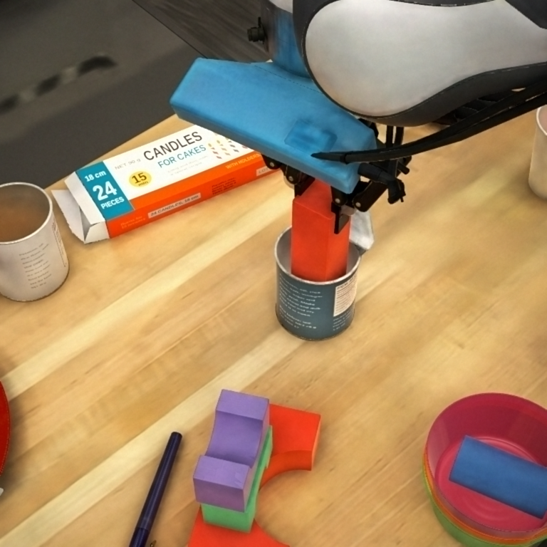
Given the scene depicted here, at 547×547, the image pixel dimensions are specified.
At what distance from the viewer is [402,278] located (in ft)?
2.91

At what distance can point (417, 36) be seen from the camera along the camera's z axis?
41.0 centimetres

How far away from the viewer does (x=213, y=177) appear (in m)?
0.94

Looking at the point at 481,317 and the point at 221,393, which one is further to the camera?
the point at 481,317

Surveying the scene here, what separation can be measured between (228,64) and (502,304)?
0.41 meters

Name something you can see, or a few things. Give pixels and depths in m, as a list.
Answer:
- blue block (498,483): 0.691 m
- dark blue pen (165,464): 0.752 m
- green block (224,518): 0.678 m
- purple block (226,445): 0.673 m

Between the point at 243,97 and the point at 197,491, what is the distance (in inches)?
11.05

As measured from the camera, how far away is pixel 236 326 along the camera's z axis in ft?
2.80

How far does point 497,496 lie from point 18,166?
200.1 cm

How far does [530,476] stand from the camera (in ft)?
2.25

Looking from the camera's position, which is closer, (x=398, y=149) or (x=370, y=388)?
(x=398, y=149)

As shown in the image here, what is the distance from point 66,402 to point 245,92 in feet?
1.19

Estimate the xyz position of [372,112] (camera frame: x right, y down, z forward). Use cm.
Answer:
(5.0, -8.0, 45.3)

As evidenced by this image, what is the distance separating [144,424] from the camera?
31.03 inches

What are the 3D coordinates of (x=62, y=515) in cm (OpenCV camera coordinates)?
(-17.2, 19.7, 73.6)

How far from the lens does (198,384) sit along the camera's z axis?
81.3cm

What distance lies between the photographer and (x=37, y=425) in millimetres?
788

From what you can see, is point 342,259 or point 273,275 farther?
point 273,275
